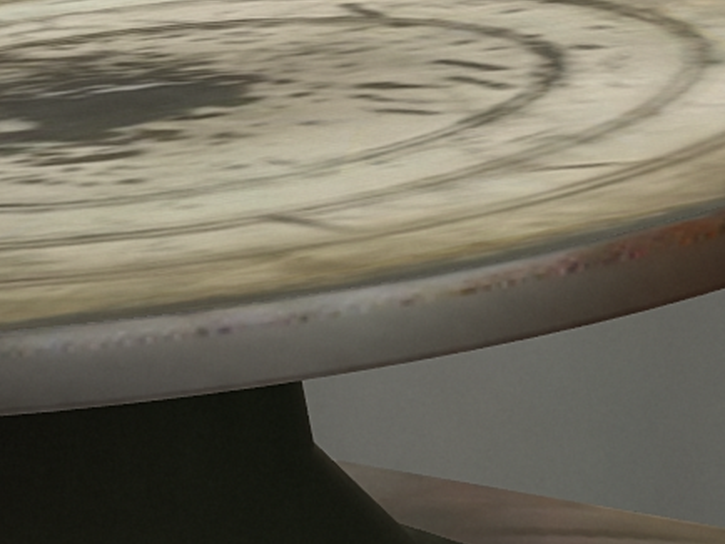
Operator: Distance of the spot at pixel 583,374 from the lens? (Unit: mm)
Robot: 1291 mm
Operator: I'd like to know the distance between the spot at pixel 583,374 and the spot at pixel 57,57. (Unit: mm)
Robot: 531 mm
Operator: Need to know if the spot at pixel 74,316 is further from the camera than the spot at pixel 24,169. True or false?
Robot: False
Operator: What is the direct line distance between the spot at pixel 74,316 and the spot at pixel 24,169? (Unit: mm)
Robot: 95 mm
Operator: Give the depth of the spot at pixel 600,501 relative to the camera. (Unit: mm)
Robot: 1298 mm
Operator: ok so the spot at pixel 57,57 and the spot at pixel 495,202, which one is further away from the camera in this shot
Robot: The spot at pixel 57,57
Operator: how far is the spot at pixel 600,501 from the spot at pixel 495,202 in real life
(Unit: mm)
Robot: 666 mm
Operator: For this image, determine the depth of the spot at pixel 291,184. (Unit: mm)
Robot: 663 mm
